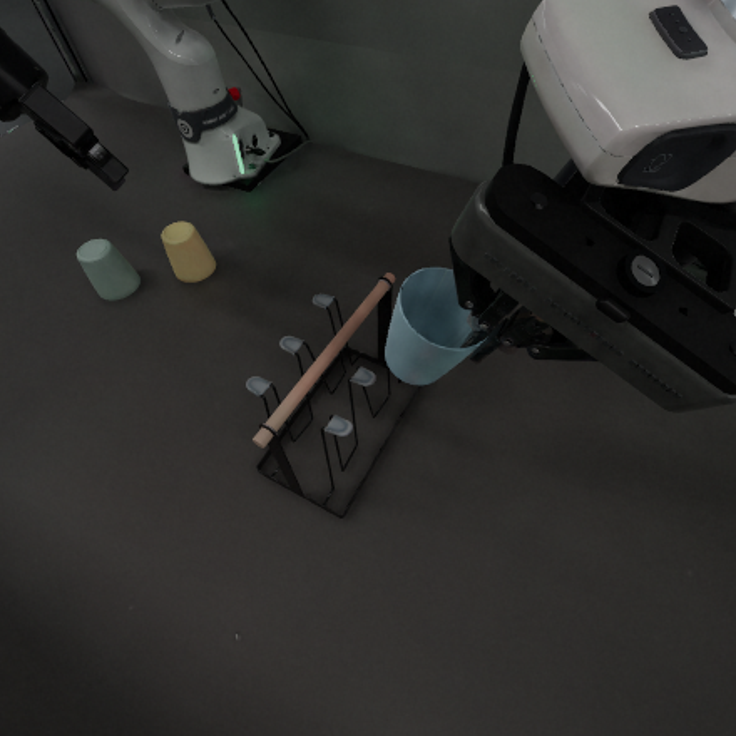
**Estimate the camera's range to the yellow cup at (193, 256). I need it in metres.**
0.735 m

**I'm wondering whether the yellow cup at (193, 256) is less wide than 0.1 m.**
Yes

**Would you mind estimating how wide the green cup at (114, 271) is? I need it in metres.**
0.068 m

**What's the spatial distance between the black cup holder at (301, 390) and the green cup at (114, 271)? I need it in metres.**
0.506 m

